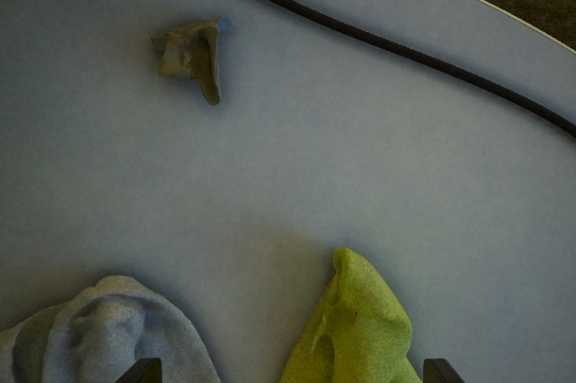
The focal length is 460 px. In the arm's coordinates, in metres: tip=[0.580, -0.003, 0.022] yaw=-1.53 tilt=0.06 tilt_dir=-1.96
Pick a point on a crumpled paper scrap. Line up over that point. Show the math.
Crumpled paper scrap: at (192, 52)
Going straight down, the gripper lands at: (294, 282)
Gap right in the picture ≈ -0.056 m
Gap up in the picture ≈ 0.134 m
Picture right, in the arm's axes = (cos(yaw), sin(yaw)) = (cos(-1.53), sin(-1.53)) = (0.041, -0.999)
Picture up, in the arm's axes = (-sin(yaw), cos(yaw)) = (0.999, 0.041)
Move = gap right × picture right + gap up × picture up = -0.056 × (0.041, -0.999) + 0.134 × (0.999, 0.041) = (0.132, 0.061) m
New position = tip + move = (0.580, -0.003) + (0.132, 0.061) = (0.712, 0.058) m
Length of the move = √(0.132² + 0.061²) = 0.145 m
Lined up to begin with (within 0.02 m)? 0.145 ≥ 0.02, so no
